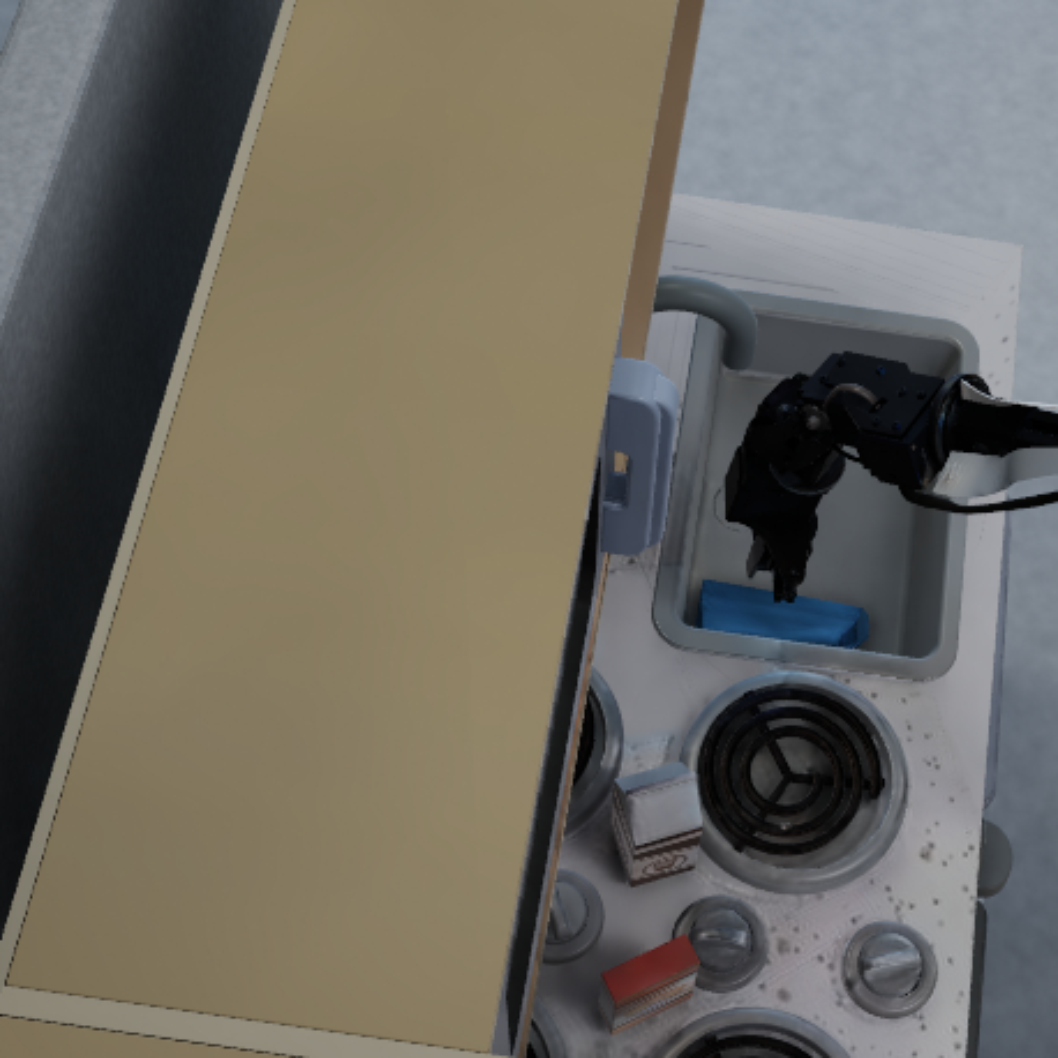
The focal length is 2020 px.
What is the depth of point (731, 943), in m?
1.109
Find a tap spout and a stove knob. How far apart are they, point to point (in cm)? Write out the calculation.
Tap spout: at (733, 319), depth ≈ 110.7 cm
Stove knob: at (897, 957), depth ≈ 111.0 cm
Difference across the image ≈ 36.2 cm
Depth difference = 111.0 − 110.7 = 0.3 cm
Distance = √(difference across the image² + depth difference²) = √(36.2² + 0.3²) = 36.2 cm
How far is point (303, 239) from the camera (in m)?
0.780
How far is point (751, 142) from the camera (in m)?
2.147
